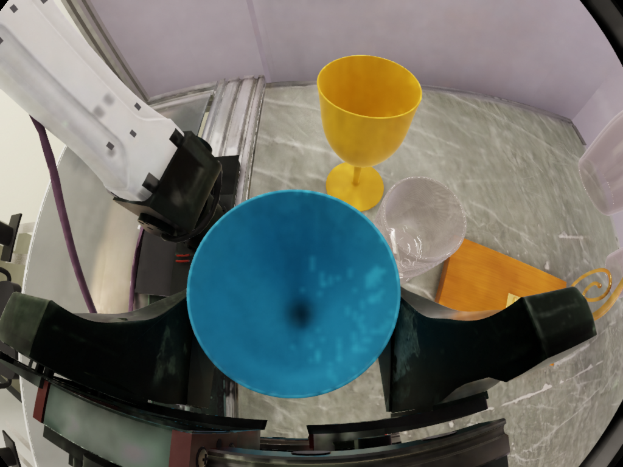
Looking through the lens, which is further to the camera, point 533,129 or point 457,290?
point 533,129

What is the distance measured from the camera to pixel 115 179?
0.455ft

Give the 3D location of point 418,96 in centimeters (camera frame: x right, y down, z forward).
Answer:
(8.4, -10.7, 17.5)

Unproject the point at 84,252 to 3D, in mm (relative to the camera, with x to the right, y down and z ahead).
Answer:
(-381, 32, 326)

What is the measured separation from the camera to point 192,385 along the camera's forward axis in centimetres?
9.2

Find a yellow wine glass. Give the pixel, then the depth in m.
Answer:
(368, 95), 0.231 m

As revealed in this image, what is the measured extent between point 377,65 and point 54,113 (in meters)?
0.243

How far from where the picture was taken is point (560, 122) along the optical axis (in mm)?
365

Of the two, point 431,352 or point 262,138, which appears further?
point 262,138

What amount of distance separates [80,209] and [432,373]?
21.94 inches

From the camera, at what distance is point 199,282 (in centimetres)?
10.2

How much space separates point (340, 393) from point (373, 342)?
0.203 m

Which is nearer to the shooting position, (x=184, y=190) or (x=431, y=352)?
(x=431, y=352)

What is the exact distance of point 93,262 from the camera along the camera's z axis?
31.9cm

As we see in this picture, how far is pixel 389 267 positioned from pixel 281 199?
0.054 m

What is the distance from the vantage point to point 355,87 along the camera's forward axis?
223mm

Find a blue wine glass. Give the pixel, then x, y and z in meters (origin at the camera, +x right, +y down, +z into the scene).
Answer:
(303, 309), at (-0.006, 0.057, 0.192)

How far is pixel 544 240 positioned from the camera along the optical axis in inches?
11.32

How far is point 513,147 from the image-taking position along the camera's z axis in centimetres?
34.4
